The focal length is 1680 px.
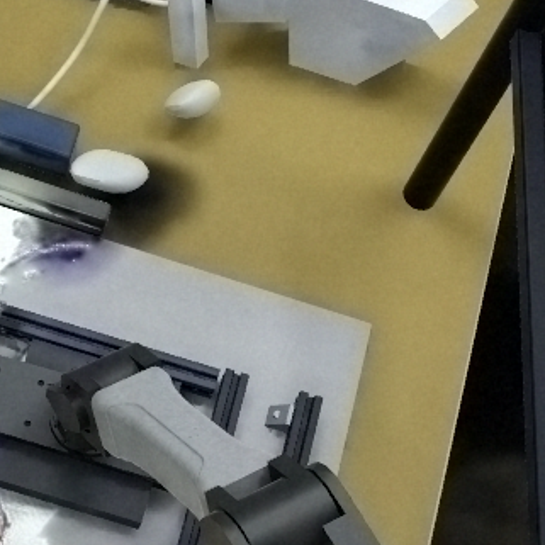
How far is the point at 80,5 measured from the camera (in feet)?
5.61

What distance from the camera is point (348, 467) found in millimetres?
1542

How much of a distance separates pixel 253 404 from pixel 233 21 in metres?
0.39

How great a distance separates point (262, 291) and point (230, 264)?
0.04 metres

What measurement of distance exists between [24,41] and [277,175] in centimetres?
28.6

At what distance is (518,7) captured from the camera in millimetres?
1395

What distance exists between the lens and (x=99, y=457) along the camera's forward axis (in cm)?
144.3

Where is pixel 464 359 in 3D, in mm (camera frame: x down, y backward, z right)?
(83, -1618, 183)

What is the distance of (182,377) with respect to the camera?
4.946ft

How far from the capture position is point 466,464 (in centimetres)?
250.4

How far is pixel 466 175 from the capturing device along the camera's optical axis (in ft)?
5.62

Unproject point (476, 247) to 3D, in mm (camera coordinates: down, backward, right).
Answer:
(-25, -1678, 201)

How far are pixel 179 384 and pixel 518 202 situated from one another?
35.8cm

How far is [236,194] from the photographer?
5.407ft
